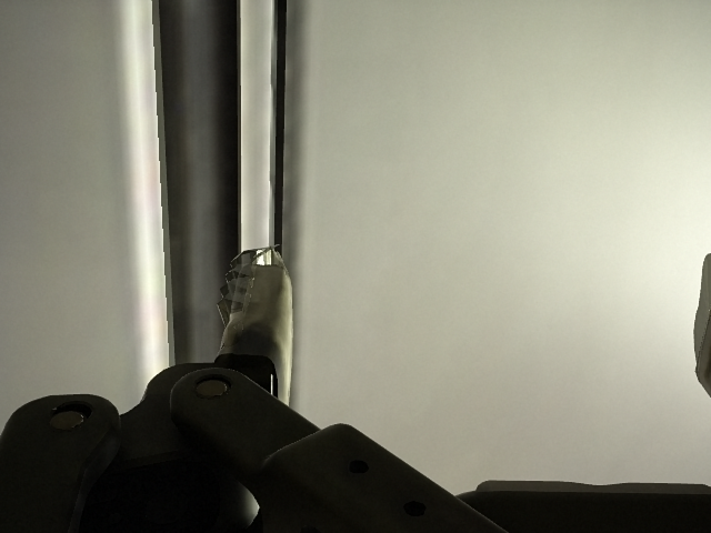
Input: Which of the two, the spot at pixel (151, 192) or the spot at pixel (537, 400), is further from the camera?
Output: The more distant is the spot at pixel (537, 400).
Input: Which is the more distant of the spot at pixel (246, 213) and the spot at pixel (642, 524)?
Output: The spot at pixel (246, 213) lies farther out.
Input: How far away does the spot at pixel (263, 242) sit from the point where this was shot?
Output: It's 21.0 cm away.
Input: If you stretched a string from the spot at pixel (246, 213) straight to the spot at pixel (537, 400), how long would it be?
Output: The distance is about 14.4 cm.
